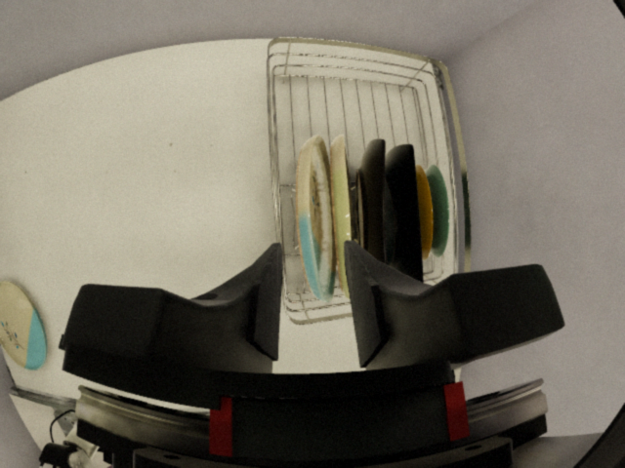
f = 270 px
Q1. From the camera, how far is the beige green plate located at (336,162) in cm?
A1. about 26.0 cm

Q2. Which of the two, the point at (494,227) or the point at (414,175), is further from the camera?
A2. the point at (494,227)

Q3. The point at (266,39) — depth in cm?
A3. about 41.6 cm

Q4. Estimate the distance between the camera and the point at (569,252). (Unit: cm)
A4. about 28.8 cm

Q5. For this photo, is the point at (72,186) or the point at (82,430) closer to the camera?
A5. the point at (82,430)

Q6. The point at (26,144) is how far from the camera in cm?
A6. about 31.4 cm

